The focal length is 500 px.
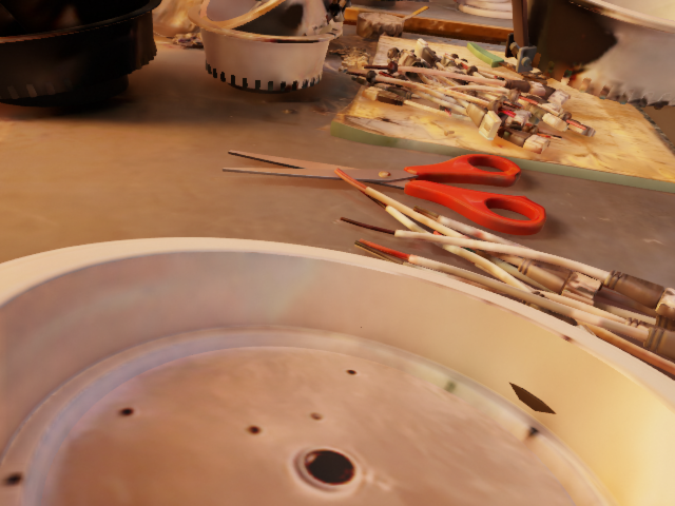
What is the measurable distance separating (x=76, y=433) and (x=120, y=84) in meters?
0.35

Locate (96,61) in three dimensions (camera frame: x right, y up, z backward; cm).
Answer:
(-15.6, 12.4, -32.4)

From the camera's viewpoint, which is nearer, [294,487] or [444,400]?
[294,487]

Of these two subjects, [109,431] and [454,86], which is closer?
[109,431]

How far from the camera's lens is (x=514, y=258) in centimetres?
22.5

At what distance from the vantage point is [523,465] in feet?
0.36

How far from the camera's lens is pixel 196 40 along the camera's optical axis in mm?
499

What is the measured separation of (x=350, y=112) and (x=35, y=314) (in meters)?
0.30

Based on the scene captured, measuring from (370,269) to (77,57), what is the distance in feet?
0.89

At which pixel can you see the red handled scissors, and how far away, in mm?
[439, 193], 276 mm

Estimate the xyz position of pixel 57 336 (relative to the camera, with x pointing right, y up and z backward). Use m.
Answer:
(-0.055, -0.017, -0.099)

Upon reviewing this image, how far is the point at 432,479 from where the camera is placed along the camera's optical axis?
0.10 metres

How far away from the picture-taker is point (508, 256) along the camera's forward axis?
0.741ft

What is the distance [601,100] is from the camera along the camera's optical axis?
0.46m

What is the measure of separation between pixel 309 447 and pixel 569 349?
6.7cm

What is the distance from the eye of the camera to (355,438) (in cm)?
10.8

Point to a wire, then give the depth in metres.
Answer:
(652, 293), 0.197 metres

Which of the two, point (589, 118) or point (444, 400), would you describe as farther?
point (589, 118)

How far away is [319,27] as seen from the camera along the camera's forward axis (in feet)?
1.25
